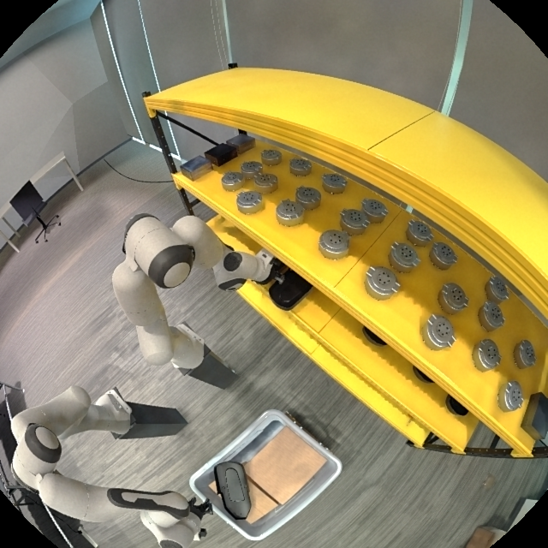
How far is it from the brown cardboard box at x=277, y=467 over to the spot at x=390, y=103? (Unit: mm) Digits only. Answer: 1419
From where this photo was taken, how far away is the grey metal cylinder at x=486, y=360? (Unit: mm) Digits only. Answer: 448
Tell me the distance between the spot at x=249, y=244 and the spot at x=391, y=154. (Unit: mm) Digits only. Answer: 1040
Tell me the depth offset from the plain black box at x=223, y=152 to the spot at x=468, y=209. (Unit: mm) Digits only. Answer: -784
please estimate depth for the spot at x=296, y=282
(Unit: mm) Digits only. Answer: 1092
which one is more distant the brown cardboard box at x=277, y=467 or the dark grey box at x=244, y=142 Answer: dark grey box
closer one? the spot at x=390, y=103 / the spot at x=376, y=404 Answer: spot at x=390, y=103
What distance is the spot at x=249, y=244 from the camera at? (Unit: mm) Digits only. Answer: 1295
